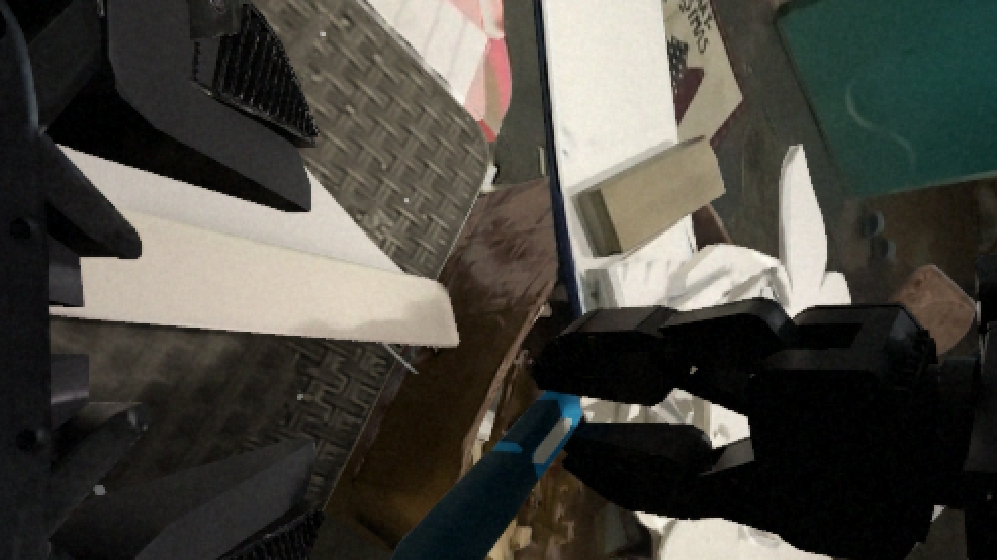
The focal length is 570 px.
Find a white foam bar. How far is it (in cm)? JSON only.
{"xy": [358, 296], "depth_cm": 30.1}
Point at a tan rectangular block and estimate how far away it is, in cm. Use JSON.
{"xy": [678, 184], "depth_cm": 48.0}
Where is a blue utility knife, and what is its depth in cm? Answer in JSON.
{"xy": [460, 514], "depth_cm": 21.8}
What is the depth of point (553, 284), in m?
0.457
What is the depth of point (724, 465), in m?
0.246
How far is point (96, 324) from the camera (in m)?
0.243
